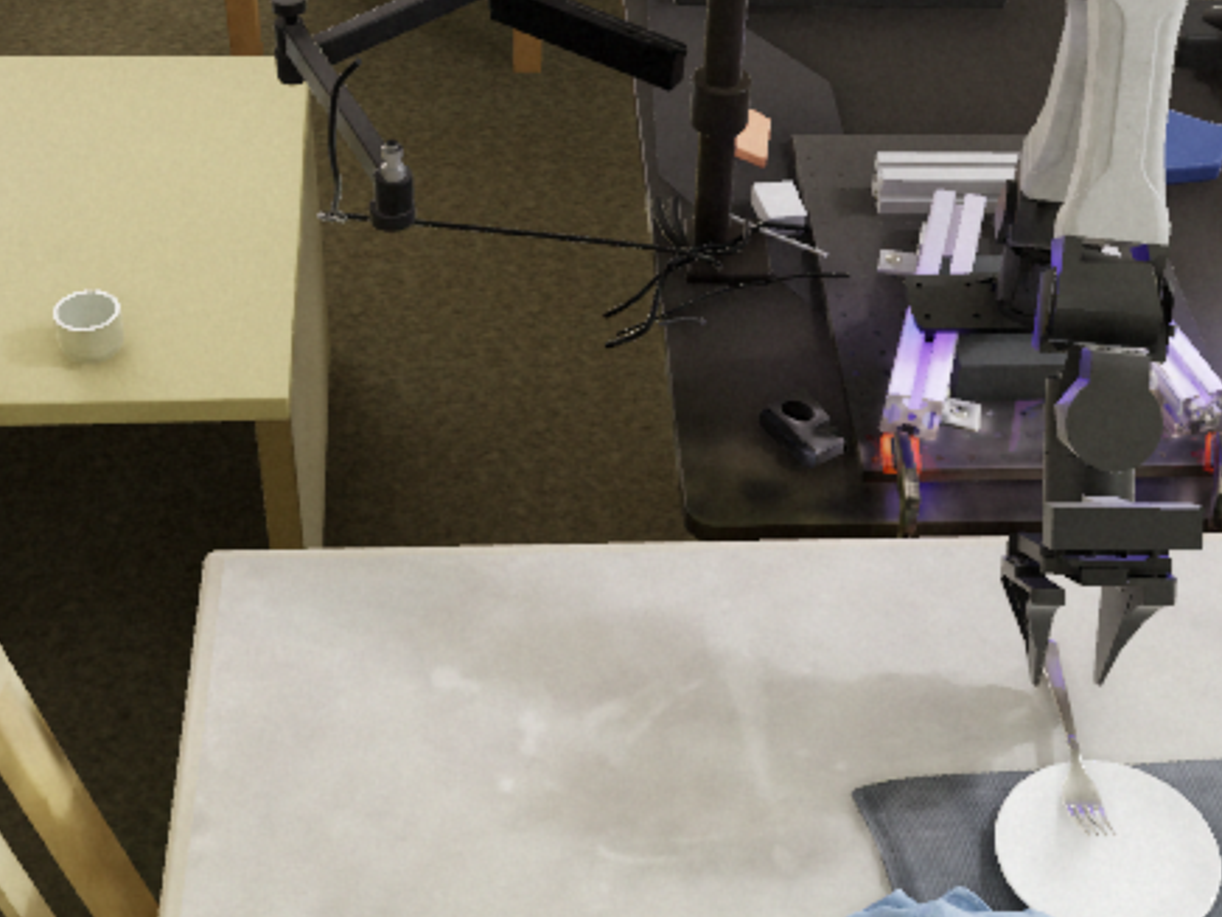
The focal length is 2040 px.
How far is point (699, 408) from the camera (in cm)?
159.6
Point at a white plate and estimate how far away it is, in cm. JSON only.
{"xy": [1086, 890], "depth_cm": 124.3}
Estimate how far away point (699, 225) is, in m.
1.71
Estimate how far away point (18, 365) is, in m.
2.00
